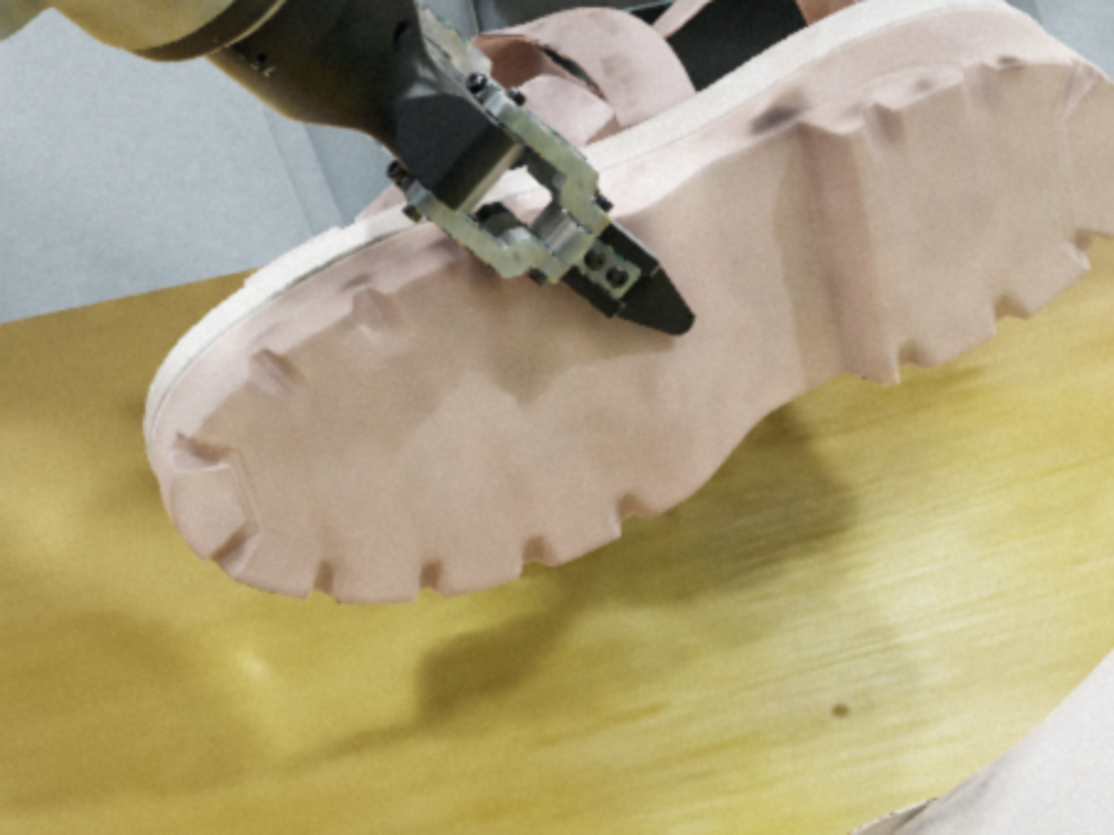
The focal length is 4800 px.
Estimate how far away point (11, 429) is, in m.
1.458
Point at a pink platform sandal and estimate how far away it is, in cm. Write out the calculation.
Location: (893, 208)
Edge pixels: (160, 492), (1039, 26)
Size in pixels = sqrt((1039 - 160)**2 + (492 - 26)**2) = 995 px
Actual size ~ 27.2 cm
Depth = focal length * actual size / size in pixels = 4800 * 27.2 / 995 = 131.2 cm
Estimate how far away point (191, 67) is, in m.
1.736
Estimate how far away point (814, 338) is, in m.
1.338
